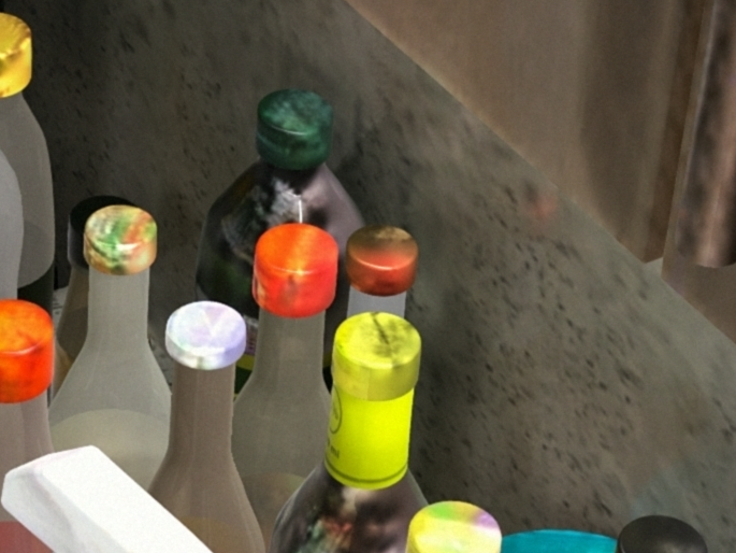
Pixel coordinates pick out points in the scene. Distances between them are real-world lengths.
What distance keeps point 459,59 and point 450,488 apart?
2.207ft

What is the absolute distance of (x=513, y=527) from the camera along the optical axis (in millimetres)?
1270

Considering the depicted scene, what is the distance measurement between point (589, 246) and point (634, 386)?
0.053m

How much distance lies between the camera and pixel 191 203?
141.8 cm

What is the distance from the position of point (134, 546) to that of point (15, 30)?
0.393 metres

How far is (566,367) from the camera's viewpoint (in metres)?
1.200

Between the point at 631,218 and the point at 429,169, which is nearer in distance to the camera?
the point at 631,218

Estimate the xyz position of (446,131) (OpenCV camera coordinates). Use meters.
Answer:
(0.030, -0.055, 1.220)

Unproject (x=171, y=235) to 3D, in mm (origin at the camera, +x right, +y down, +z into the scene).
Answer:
(-88, -18, 1444)

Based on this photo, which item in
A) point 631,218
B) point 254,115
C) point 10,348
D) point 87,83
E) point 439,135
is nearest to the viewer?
point 631,218

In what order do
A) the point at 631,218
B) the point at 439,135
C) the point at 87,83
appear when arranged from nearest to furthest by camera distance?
the point at 631,218, the point at 439,135, the point at 87,83

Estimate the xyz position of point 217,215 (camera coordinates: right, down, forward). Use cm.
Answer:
(-5.9, -2.4, 127.3)

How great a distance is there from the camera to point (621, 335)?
1.162 meters

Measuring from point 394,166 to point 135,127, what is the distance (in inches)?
8.47

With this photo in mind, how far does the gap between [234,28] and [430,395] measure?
17.5cm

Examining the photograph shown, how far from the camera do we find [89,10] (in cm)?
144.3

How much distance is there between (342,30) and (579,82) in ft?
2.157

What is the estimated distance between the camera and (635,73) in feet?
1.944

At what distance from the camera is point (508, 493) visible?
1264mm

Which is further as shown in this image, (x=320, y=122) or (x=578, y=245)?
(x=320, y=122)

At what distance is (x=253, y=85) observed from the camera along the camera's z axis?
4.386 feet

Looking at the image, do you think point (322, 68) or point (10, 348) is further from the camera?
point (322, 68)

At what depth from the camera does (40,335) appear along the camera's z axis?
110.5cm
